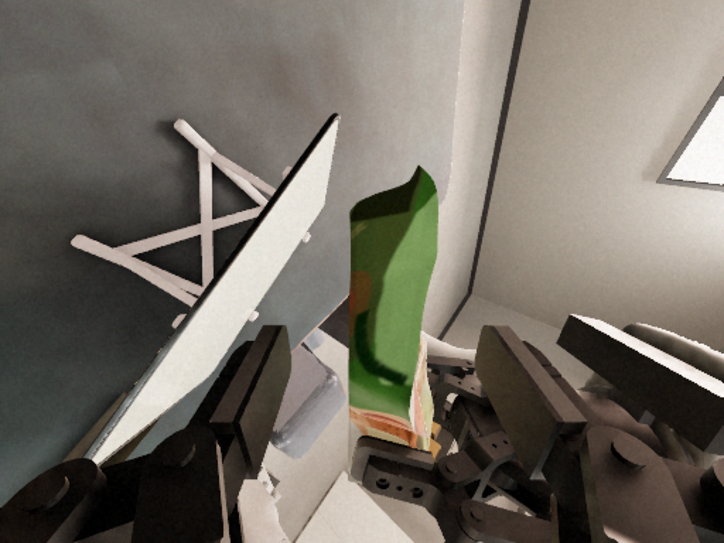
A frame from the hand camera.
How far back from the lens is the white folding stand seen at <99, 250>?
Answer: The camera's distance to the white folding stand seen at <99, 250> comes out to 0.247 meters.
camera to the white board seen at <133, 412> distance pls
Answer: The white board seen at <133, 412> appears at a camera distance of 0.174 meters.
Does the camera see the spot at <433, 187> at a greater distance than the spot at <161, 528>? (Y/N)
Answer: Y
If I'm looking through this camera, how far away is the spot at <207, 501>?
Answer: The spot at <207, 501> sits 0.044 meters from the camera.
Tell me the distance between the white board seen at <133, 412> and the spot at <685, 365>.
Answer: A string stretched from the white board seen at <133, 412> to the spot at <685, 365> would measure 0.328 meters.
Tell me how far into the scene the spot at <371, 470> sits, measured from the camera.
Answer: Judging by eye, the spot at <371, 470> is 0.124 meters from the camera.
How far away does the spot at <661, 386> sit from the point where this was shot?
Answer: From the viewpoint of this photo, the spot at <661, 386> is 0.135 meters away.
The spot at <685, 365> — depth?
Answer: The image puts the spot at <685, 365> at a depth of 0.143 meters.
